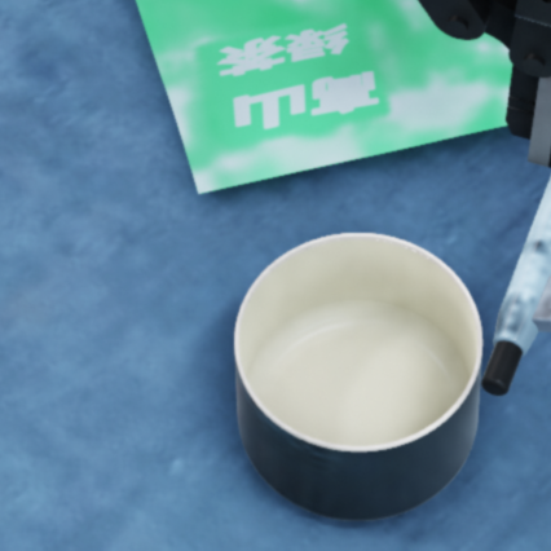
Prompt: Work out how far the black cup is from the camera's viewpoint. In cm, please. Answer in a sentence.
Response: The depth is 73.7 cm.

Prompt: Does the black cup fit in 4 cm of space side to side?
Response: No.

